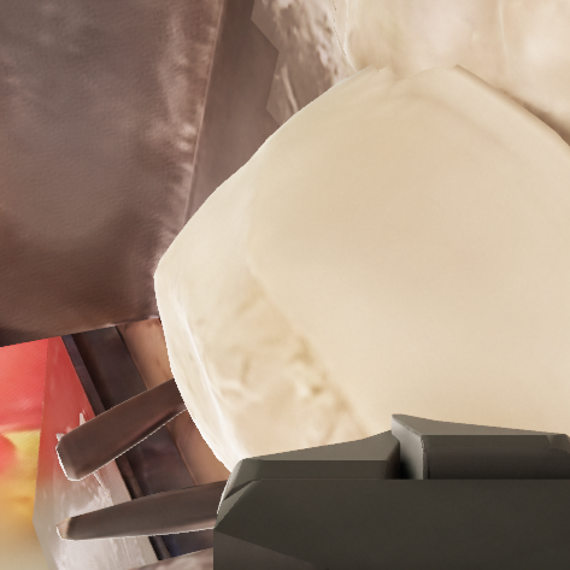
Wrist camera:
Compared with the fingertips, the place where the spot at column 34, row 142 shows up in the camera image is higher.
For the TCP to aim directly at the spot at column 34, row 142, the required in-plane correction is 188 mm left and 25 mm up.
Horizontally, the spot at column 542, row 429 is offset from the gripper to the right.
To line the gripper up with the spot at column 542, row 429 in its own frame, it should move 44 mm right and 32 mm down.
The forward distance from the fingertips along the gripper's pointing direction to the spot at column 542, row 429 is 82 mm.
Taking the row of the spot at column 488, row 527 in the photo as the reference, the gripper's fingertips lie above it.
